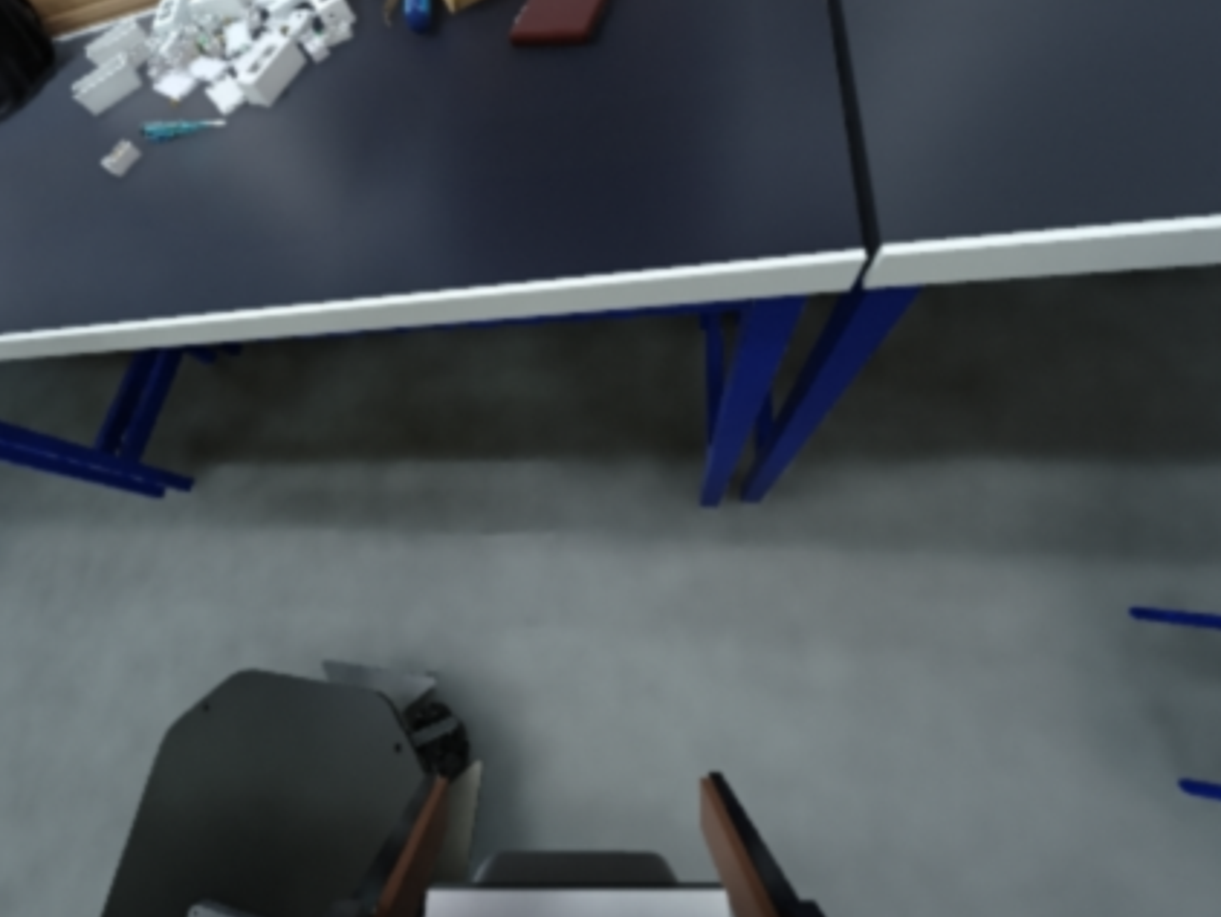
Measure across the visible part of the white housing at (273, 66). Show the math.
Real size ≈ 8.5 cm
Endpoints: (247, 98), (294, 42)
Size in pixels = √((294 - 247)² + (98 - 42)²) = 73 px
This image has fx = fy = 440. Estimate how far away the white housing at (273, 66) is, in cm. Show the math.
Distance = focal length · real size / size in pixels = 440 · 8.5 / 73 = 51.2 cm
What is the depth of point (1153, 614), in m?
0.75
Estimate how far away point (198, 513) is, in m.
1.30
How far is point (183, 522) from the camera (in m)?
1.30
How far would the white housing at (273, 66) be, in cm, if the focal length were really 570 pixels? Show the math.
Distance = focal length · real size / size in pixels = 570 · 8.5 / 73 = 66.4 cm
